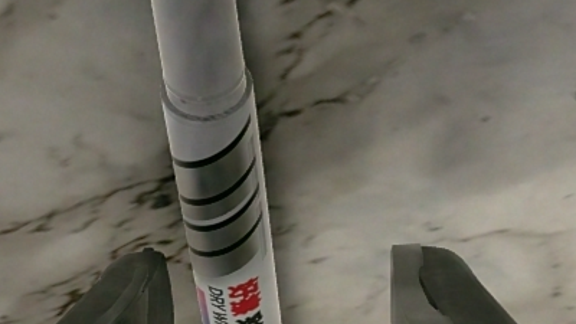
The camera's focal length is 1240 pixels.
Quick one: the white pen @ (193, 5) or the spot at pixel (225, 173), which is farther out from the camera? The spot at pixel (225, 173).
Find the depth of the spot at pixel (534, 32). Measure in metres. 0.14 metres.
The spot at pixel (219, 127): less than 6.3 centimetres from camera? No.
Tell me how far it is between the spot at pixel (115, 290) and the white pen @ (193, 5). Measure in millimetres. 34 millimetres.
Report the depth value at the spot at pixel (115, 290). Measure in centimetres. 13 centimetres.
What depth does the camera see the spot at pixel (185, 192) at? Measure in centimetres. 14 centimetres.
